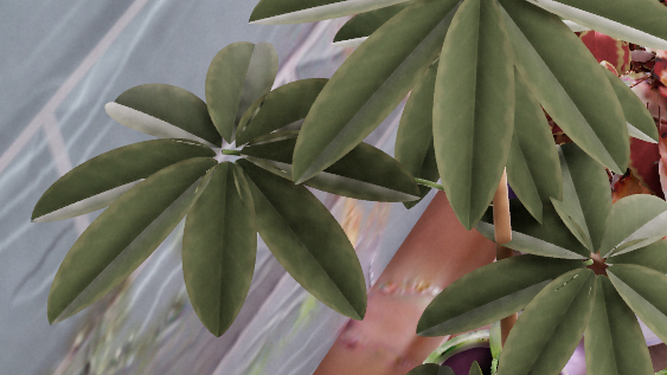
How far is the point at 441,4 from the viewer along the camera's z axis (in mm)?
744

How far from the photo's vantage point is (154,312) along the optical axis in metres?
1.248

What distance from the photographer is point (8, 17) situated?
0.940 metres

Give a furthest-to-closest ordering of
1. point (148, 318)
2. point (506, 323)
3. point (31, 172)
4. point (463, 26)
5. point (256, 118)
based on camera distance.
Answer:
point (148, 318) > point (31, 172) > point (506, 323) > point (256, 118) > point (463, 26)

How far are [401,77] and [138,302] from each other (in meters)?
0.518

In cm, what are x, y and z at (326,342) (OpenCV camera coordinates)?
(-0.6, 13.4, 158.8)

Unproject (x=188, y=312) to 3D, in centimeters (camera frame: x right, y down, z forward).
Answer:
(-10.1, 8.8, 129.9)

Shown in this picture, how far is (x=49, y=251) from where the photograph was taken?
108.2cm

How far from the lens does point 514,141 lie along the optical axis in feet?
2.957

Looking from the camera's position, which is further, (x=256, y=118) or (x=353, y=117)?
(x=256, y=118)

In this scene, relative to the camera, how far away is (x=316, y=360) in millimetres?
1585

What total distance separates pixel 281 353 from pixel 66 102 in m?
0.517

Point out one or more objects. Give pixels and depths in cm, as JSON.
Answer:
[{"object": "potted plant", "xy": [470, 79], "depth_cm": 72.7}]

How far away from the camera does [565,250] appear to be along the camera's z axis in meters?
0.885

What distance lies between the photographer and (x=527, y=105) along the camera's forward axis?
900mm

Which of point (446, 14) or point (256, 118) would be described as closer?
point (446, 14)

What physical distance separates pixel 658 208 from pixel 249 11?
0.356 meters

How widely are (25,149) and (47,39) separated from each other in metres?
0.066
